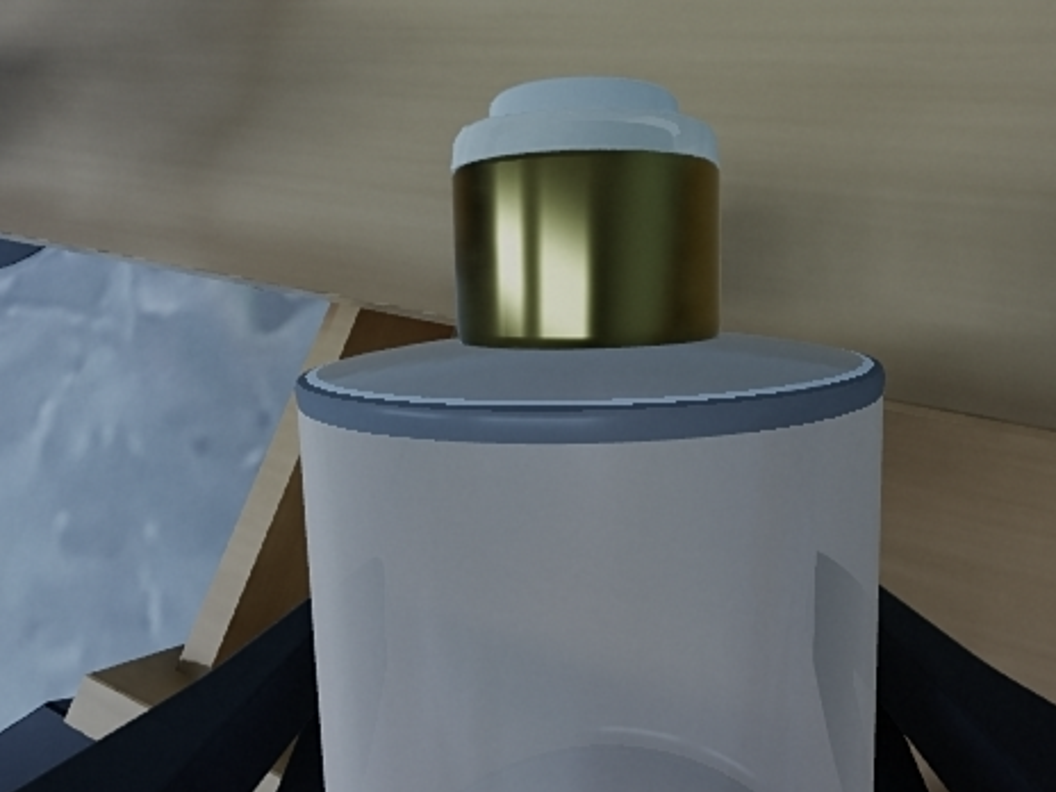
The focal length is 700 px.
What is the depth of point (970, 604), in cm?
22.5
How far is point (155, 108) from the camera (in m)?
0.254
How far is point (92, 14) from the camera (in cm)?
28.4
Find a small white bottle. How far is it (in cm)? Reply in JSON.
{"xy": [583, 495], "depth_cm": 5.5}
